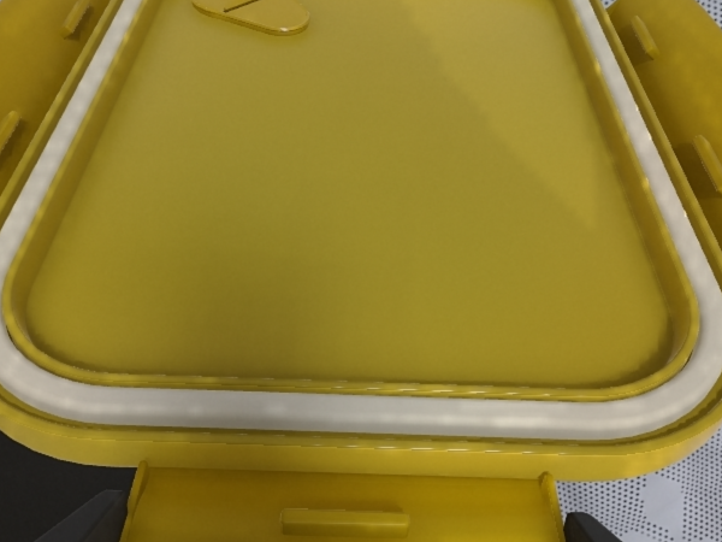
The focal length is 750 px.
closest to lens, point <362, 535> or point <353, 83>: point <362, 535>
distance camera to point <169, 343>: 0.131 meters
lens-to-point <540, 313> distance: 0.139 meters
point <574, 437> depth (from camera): 0.116 meters
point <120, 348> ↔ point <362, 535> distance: 0.054 meters
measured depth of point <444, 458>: 0.113 meters
